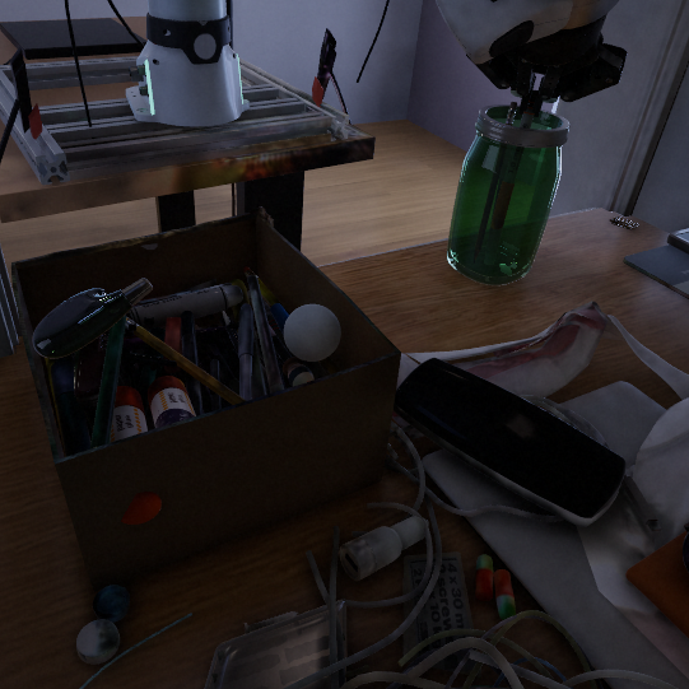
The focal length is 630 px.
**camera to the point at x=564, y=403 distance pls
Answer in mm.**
516mm

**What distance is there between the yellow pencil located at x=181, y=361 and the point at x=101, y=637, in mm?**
175mm

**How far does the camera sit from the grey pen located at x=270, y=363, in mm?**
435mm

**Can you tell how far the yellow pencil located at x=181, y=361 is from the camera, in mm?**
428mm

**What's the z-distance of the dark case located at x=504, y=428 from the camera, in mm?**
436mm

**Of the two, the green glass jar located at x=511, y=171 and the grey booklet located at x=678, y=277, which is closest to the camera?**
the green glass jar

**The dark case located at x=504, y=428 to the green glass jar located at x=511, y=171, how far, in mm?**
281mm

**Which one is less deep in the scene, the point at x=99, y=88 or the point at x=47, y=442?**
the point at x=47, y=442

